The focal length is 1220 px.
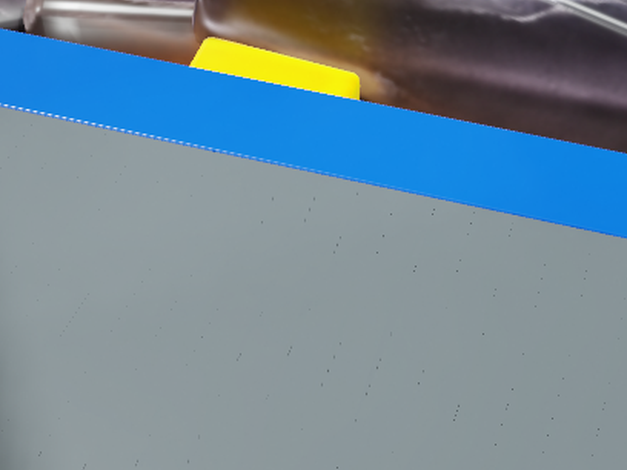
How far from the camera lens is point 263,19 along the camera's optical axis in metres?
0.59

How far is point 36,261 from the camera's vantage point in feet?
1.51

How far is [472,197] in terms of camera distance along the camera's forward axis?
47.6cm

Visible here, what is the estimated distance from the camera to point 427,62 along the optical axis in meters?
0.58

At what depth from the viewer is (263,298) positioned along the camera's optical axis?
0.45 metres

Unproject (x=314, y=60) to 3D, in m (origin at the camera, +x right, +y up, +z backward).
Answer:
(0.001, 0.086, -0.597)

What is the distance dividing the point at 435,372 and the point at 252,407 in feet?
0.21

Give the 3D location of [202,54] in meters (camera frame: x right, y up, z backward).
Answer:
(-0.053, 0.088, -0.594)

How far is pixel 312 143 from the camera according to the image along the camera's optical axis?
0.50 m

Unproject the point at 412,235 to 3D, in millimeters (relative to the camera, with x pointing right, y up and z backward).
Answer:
(38, 0, -464)

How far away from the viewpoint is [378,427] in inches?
15.97

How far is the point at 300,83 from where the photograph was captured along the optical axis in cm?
58.0

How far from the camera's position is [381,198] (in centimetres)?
47.8

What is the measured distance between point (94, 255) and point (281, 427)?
0.344 ft
